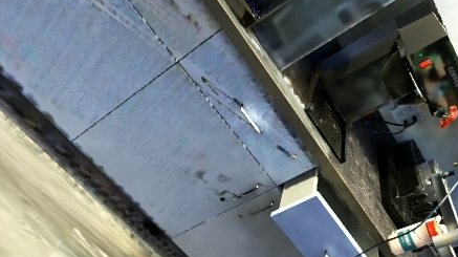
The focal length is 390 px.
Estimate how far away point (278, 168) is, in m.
1.266
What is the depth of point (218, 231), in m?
1.460
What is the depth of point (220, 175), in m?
1.314
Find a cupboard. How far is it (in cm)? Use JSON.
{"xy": [165, 145], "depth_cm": 127.6}
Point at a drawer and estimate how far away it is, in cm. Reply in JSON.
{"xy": [243, 116], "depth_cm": 117.9}
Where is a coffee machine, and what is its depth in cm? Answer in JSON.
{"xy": [415, 56], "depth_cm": 104.9}
